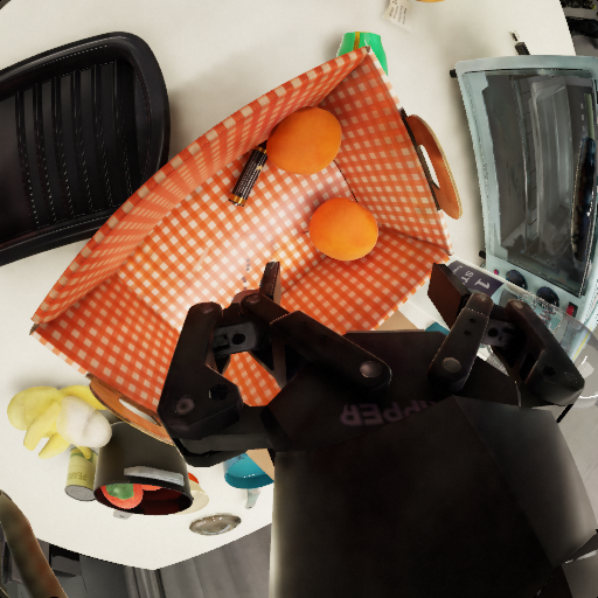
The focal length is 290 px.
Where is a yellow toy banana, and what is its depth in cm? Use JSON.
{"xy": [40, 415], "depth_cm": 18.3}
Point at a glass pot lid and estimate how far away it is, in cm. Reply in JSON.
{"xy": [224, 522], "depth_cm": 45.1}
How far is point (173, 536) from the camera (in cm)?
44.4
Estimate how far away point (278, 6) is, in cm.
16.1
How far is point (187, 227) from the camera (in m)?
0.219
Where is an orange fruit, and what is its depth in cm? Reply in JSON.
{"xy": [352, 238], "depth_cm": 22.3}
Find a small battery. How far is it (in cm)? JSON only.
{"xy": [250, 176], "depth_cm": 20.7}
